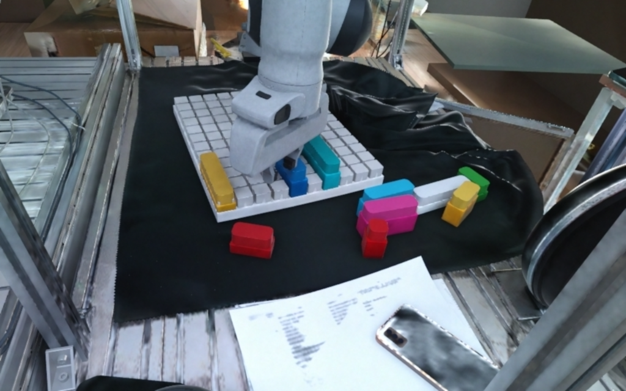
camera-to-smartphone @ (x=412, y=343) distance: 53 centimetres
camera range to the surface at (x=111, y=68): 95 centimetres
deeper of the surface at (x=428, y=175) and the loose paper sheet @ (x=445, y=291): the surface at (x=428, y=175)
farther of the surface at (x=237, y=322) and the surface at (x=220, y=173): the surface at (x=220, y=173)
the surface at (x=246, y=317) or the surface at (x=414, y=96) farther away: the surface at (x=414, y=96)
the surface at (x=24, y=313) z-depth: 46 centimetres
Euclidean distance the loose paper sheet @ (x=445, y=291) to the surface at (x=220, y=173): 40 centimetres
